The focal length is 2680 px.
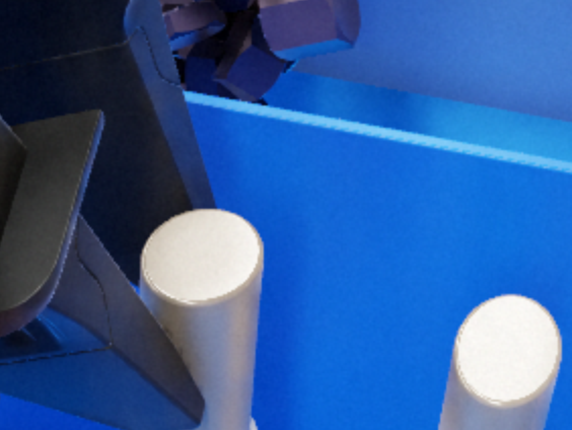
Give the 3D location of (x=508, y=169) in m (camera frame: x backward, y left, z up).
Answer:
(-0.413, -0.034, 0.007)

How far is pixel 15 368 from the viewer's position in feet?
1.160

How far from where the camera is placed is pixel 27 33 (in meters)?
0.356

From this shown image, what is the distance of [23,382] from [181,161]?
0.038m

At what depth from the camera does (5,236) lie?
0.309m

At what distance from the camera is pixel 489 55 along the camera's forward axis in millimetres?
551

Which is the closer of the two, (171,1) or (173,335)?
(173,335)

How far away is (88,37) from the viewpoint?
13.93 inches

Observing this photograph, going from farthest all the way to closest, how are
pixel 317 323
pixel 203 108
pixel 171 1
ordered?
pixel 171 1, pixel 317 323, pixel 203 108

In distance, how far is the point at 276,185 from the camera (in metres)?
0.428

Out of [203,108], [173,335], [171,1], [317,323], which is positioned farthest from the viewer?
[171,1]

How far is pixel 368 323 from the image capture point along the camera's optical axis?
1.486 ft

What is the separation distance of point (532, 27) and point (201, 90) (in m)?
0.070

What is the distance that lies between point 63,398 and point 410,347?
10.5 cm

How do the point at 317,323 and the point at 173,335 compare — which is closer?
the point at 173,335

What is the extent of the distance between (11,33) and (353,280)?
105mm

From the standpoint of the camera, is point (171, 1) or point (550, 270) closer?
point (550, 270)

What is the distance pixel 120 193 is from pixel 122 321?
0.031m

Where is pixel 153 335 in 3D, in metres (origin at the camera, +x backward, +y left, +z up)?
(-0.358, 0.018, -0.016)

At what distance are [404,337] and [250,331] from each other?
0.279ft

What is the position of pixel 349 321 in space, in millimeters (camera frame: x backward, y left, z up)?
(-453, -11, -18)

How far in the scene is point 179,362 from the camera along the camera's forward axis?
366 millimetres

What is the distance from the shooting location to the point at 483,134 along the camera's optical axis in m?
0.559
